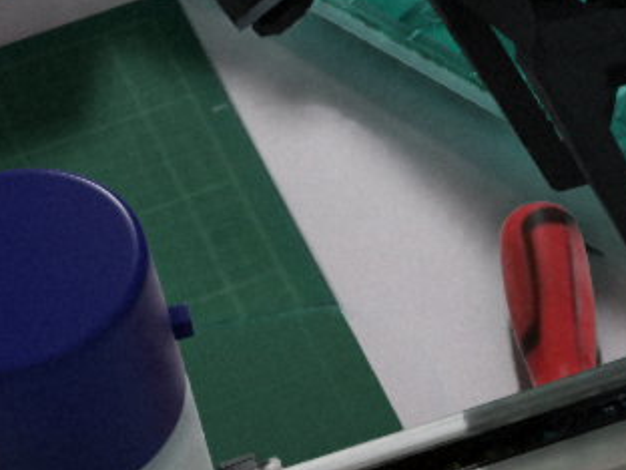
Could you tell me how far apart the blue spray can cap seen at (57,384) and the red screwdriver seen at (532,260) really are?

33.8 cm

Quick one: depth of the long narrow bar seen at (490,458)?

60.3 cm

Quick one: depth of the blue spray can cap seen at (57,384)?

41.1 cm

